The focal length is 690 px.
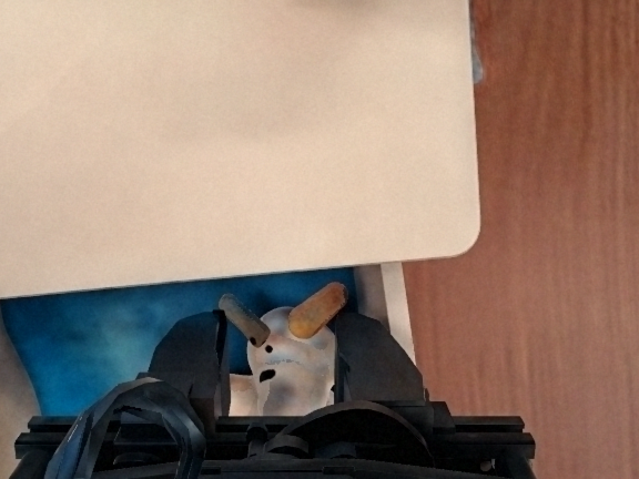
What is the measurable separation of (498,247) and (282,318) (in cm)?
11.4

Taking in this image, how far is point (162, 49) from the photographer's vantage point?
0.14m

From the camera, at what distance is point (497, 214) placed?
266 mm

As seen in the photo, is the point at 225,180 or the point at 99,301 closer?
the point at 225,180

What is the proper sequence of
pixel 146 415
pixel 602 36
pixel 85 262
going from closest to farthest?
pixel 146 415 → pixel 85 262 → pixel 602 36

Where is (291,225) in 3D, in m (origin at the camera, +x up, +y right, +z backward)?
(0.003, -0.006, -0.151)

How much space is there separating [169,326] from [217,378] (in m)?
0.07

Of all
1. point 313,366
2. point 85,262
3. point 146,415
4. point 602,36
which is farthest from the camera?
point 602,36

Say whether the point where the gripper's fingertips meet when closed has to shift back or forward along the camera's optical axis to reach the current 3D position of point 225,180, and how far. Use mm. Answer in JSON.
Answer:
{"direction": "back", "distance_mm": 32}

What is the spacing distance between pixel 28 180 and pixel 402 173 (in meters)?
0.08

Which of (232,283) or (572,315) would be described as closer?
(232,283)

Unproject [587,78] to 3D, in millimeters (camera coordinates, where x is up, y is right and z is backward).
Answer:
(62, 102, -266)

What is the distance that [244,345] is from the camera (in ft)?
0.69

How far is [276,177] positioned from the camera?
150mm

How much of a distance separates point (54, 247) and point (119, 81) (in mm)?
38

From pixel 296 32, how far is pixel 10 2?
0.194 feet

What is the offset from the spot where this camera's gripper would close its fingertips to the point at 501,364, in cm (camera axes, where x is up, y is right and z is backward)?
(-1.8, 8.2, -9.3)

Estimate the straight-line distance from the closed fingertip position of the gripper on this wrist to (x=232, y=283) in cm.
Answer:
3.6

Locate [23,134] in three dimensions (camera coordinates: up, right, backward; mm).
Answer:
(22, -62, -142)

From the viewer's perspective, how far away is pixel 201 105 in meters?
0.15

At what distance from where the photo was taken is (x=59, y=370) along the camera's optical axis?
0.668 feet

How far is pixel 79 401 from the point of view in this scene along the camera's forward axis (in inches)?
8.21

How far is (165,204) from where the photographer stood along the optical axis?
5.77 inches

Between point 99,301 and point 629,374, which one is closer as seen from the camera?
point 99,301

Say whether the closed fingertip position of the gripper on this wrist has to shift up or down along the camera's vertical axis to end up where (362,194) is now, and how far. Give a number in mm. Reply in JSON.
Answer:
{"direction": "up", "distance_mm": 41}

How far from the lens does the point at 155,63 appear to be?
0.14 meters
